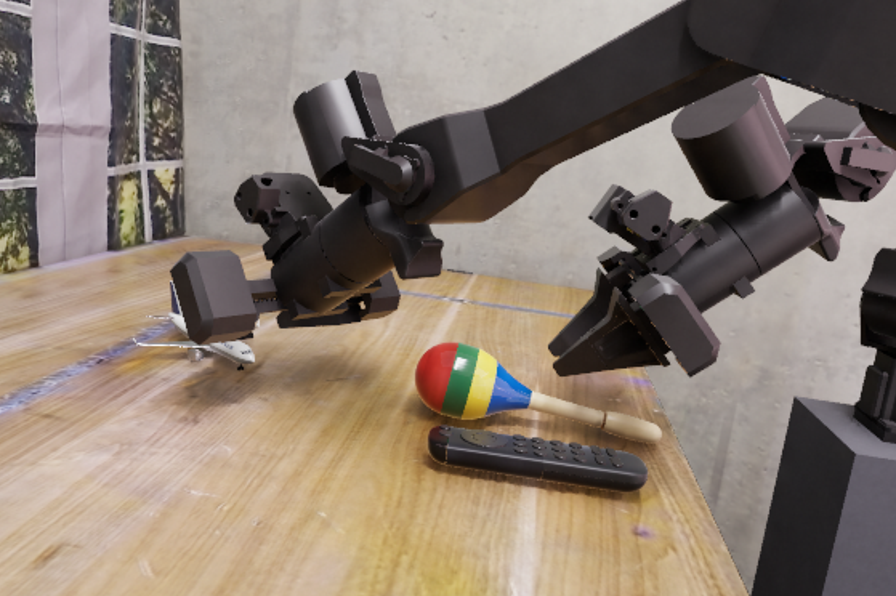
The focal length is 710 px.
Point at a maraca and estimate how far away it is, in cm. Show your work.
Location: (480, 378)
Endpoints: (416, 368), (660, 438)
Size in the image = sqrt((660 - 416)^2 + (438 - 368)^2) = 254 px
Real size ≈ 19.1 cm
Depth = focal length * real size / size in the image = 710 * 19.1 / 254 = 53.4 cm
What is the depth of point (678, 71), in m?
0.311
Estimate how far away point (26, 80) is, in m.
0.837
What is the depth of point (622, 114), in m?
0.334
